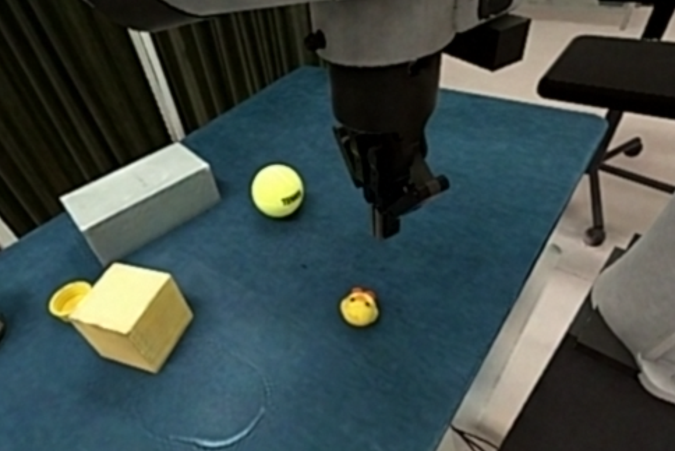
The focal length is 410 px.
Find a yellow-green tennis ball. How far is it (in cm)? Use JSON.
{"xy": [275, 185], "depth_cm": 50.6}
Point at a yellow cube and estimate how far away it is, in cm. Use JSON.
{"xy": [123, 326], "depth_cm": 36.3}
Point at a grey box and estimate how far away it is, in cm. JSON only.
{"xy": [127, 193], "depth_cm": 52.7}
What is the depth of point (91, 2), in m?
0.151
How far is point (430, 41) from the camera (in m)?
0.227
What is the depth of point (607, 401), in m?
0.396
